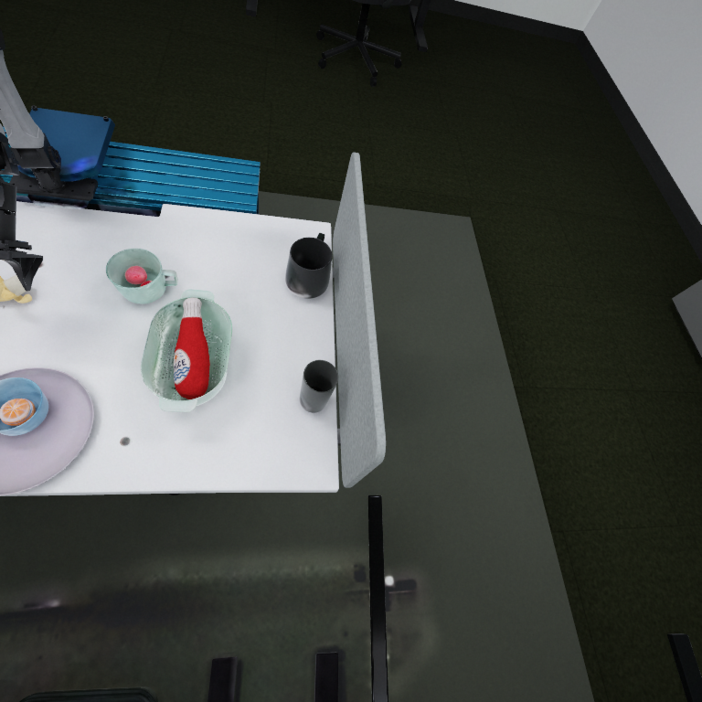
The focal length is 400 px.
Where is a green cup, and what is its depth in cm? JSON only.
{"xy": [148, 263], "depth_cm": 104.2}
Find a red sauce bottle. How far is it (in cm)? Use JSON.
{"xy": [196, 383], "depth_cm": 88.4}
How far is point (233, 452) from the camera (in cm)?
89.9
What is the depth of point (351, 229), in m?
0.947
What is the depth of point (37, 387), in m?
0.834
